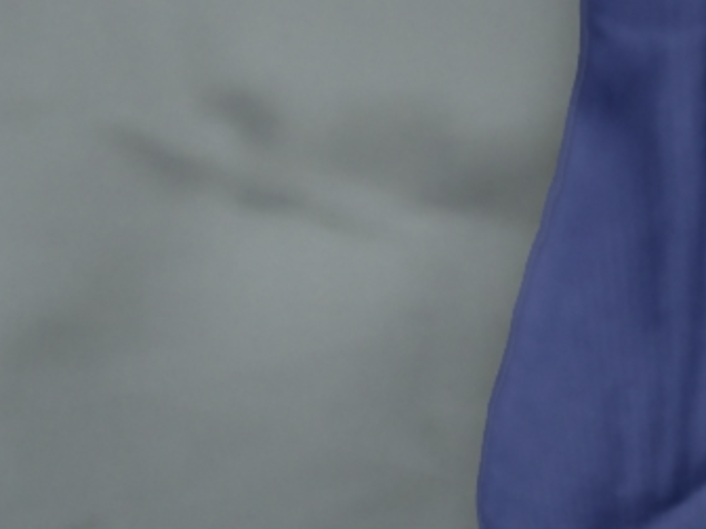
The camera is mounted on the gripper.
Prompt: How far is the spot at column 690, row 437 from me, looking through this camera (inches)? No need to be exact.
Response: Around 8 in.

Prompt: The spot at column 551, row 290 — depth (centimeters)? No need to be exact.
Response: Around 18 cm.

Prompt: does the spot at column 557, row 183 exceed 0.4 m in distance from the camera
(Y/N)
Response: N.

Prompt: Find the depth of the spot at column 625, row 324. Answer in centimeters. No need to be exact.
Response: Around 18 cm.

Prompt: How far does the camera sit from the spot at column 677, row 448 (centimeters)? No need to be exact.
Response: Around 19 cm.

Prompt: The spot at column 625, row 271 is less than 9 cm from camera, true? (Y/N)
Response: N.

